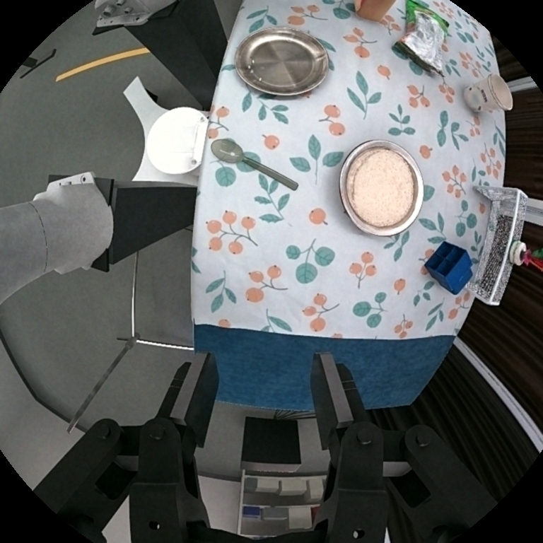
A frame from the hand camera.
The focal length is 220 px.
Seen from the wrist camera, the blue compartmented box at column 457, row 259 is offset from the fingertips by 33 centimeters right.
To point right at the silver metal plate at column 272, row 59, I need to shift 0 centimeters right and 29 centimeters up.
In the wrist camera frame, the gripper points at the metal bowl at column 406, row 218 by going up.
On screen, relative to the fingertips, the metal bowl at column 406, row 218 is higher.
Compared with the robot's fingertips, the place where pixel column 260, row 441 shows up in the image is lower.
